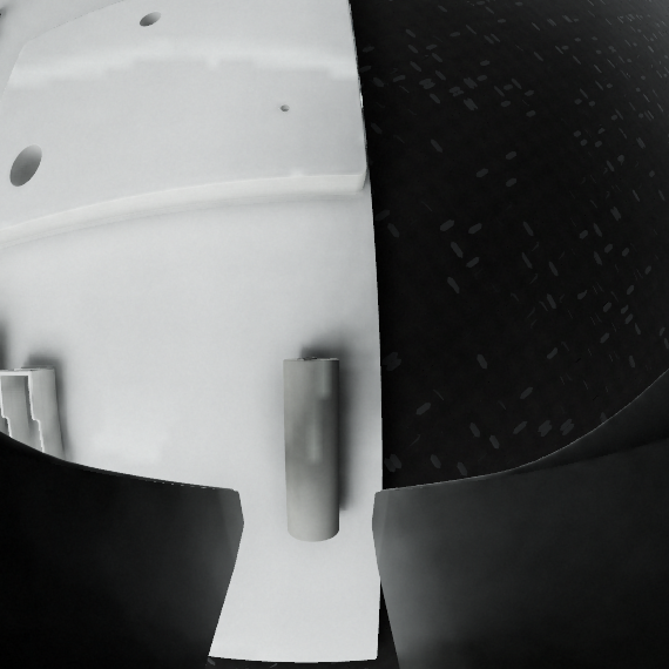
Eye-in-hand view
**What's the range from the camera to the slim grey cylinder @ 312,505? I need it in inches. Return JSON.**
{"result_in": 3.6}

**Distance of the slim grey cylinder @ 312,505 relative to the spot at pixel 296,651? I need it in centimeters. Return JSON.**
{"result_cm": 7.5}

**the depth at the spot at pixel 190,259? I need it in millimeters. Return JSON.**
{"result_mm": 106}

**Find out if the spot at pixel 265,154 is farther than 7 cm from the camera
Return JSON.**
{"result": true}

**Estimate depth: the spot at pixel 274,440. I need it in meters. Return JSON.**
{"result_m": 0.105}

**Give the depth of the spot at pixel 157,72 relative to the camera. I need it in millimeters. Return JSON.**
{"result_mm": 94}

